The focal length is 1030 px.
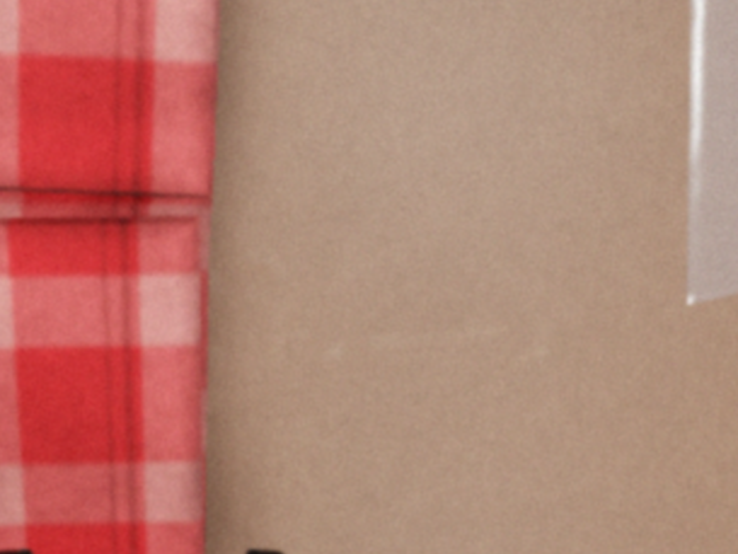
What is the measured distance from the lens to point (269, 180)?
0.212 m

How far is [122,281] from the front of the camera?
0.661 feet

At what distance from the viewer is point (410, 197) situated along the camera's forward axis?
21.8 centimetres

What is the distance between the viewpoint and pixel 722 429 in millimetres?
242

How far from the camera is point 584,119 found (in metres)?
0.221

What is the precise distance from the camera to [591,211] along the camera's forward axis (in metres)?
0.226

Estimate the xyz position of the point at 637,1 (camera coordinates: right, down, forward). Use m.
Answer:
(0.052, -0.055, 0.218)

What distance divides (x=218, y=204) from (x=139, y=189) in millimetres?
19

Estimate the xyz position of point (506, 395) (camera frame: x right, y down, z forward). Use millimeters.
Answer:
(30, 26, 231)

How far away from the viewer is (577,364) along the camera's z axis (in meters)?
0.232

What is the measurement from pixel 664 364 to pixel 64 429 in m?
0.131

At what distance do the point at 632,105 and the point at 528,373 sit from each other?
0.196 ft

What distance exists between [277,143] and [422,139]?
3.0 cm

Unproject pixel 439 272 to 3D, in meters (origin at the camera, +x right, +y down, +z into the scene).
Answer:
(0.014, -0.001, 0.223)

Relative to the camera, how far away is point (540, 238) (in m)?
0.225

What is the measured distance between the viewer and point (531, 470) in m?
0.236
